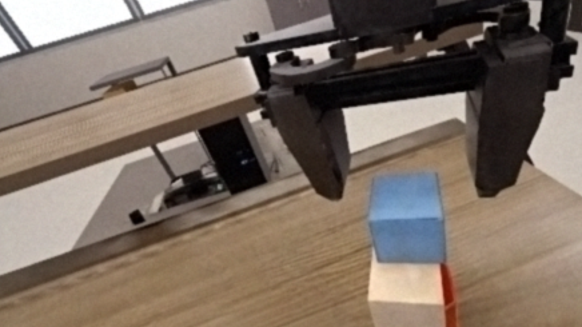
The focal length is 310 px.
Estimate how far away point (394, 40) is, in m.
0.091
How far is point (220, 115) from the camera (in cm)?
28.0
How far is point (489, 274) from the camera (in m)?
0.225
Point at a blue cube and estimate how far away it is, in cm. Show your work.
Pixel: (419, 211)
Edge pixels: (403, 174), (408, 262)
Apparent size = √((408 - 403)² + (262 - 174)²) = 88 px
Physical size ≈ 3.8 cm
Depth = focal length × physical size / apparent size = 310 × 3.8 / 88 = 13.4 cm
